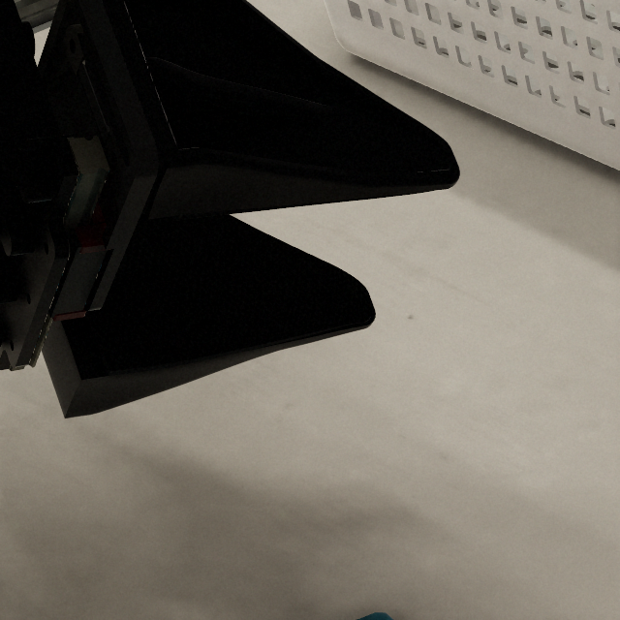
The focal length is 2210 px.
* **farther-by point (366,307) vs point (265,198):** 0.076m
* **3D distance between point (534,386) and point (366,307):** 0.084m
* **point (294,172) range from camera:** 0.472m
